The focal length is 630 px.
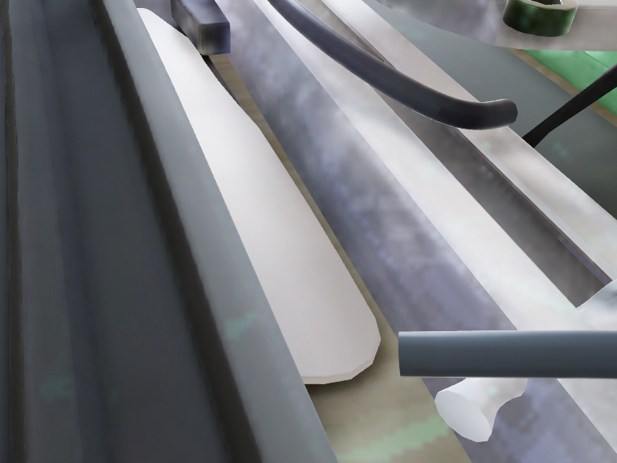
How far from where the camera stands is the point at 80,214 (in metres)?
0.15

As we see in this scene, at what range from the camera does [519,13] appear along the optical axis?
0.370 ft

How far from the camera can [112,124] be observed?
178 millimetres

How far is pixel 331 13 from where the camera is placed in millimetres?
211

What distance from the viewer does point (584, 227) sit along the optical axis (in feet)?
0.41

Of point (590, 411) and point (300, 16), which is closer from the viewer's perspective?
point (590, 411)

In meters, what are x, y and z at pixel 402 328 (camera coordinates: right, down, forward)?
(0.021, 0.022, 0.143)

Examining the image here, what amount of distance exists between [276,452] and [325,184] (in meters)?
0.09

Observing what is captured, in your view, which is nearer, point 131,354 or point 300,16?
point 131,354

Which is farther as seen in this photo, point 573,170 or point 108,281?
point 573,170

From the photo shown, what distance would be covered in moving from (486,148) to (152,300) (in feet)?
0.27

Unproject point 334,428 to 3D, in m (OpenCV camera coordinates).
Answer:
(0.005, 0.041, 0.130)

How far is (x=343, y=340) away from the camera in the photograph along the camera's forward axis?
141mm

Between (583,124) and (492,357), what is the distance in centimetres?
16.5

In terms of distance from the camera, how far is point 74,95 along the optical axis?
0.19 metres

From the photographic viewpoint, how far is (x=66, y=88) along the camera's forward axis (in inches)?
7.64

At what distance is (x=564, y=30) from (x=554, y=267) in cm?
4.6

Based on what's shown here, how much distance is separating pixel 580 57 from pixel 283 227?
6.15 inches

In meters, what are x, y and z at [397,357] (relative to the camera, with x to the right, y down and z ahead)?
(0.020, 0.029, 0.145)

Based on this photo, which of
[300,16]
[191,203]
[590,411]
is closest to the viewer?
[590,411]

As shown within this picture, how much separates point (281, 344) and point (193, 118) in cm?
11.9

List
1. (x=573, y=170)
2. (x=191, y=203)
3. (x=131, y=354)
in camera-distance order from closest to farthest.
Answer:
(x=131, y=354)
(x=191, y=203)
(x=573, y=170)

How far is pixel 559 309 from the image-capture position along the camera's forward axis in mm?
107
